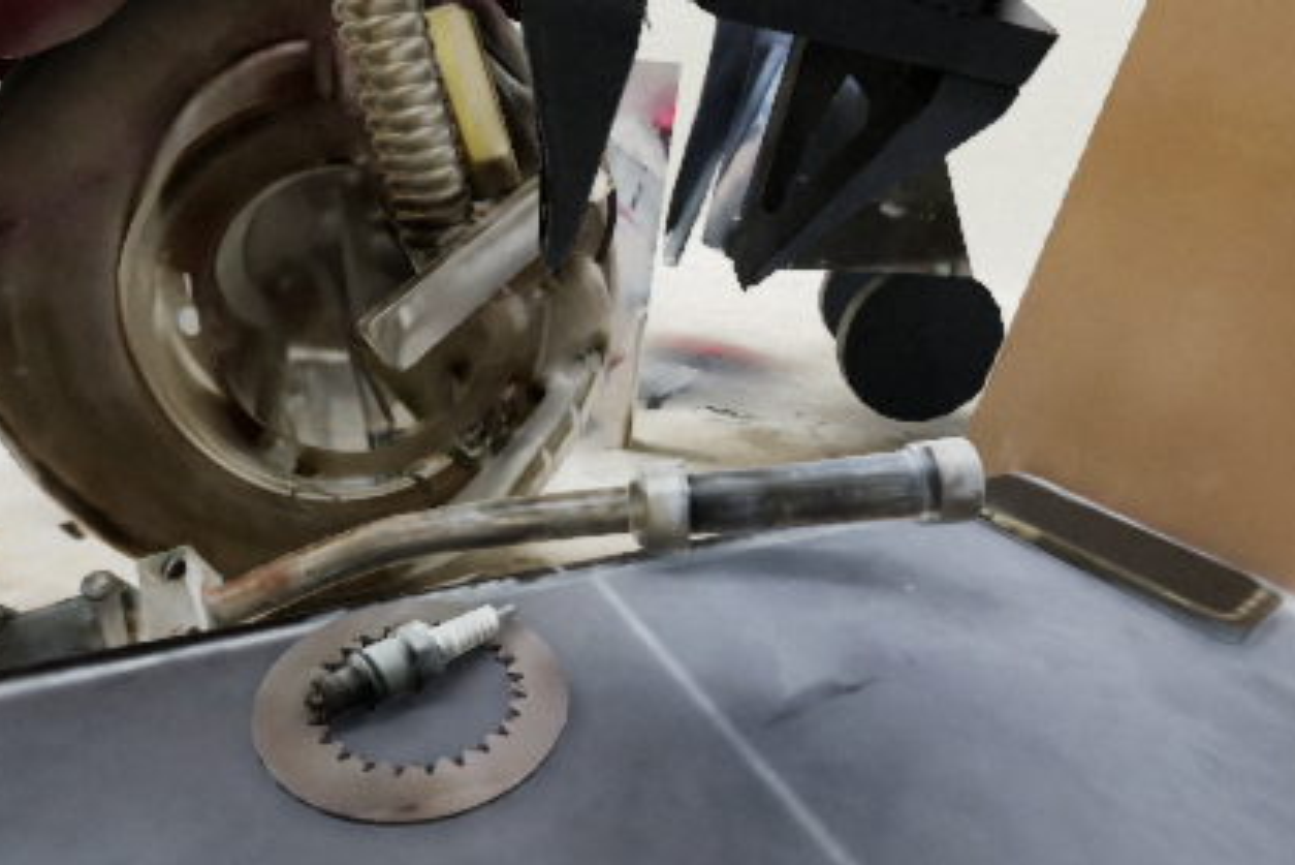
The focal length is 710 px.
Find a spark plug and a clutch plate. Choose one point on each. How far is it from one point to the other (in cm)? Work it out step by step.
Spark plug: pixel (391, 658), depth ~ 22.1 cm
Clutch plate: pixel (518, 739), depth ~ 21.7 cm
Difference across the image ~ 4.7 cm
Depth difference = 22.1 - 21.7 = 0.4 cm
Distance = sqrt(difference across the image**2 + depth difference**2) = sqrt(4.7**2 + 0.4**2) = 4.7 cm
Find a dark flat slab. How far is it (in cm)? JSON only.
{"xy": [1123, 559], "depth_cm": 37.7}
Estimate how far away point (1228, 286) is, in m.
0.388
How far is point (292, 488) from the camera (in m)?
0.491
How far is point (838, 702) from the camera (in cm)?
25.7
